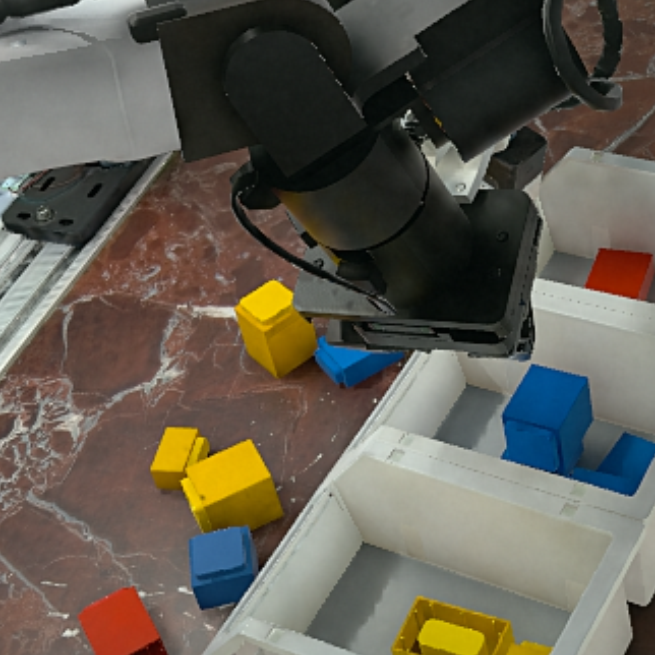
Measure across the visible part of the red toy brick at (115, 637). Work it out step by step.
Actual size ≈ 3.1 cm
Endpoints: (93, 649), (151, 620)
Size in the image = √((151 - 93)² + (649 - 620)²) = 65 px
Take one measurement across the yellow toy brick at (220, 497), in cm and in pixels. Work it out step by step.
Actual size ≈ 4.4 cm
Endpoints: (192, 510), (270, 475)
Size in the image = √((270 - 192)² + (510 - 475)²) = 85 px
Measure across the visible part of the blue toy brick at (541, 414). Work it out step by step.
Actual size ≈ 4.5 cm
Endpoints: (510, 397), (583, 437)
Size in the image = √((583 - 510)² + (437 - 397)²) = 83 px
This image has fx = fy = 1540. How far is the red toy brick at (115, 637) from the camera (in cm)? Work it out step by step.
Distance = focal length × actual size / size in the image = 1540 × 3.1 / 65 = 73.4 cm
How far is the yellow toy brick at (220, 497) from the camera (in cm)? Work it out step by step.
Distance = focal length × actual size / size in the image = 1540 × 4.4 / 85 = 79.7 cm
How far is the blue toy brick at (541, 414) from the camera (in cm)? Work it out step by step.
Distance = focal length × actual size / size in the image = 1540 × 4.5 / 83 = 83.5 cm
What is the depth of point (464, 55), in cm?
58.1
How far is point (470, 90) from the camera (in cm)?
58.1
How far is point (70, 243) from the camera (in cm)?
104.5
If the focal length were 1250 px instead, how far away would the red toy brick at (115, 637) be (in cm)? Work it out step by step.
Distance = focal length × actual size / size in the image = 1250 × 3.1 / 65 = 59.6 cm
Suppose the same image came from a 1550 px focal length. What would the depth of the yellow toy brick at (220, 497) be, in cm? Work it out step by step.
Distance = focal length × actual size / size in the image = 1550 × 4.4 / 85 = 80.2 cm
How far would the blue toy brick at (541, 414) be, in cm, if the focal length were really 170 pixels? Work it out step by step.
Distance = focal length × actual size / size in the image = 170 × 4.5 / 83 = 9.2 cm
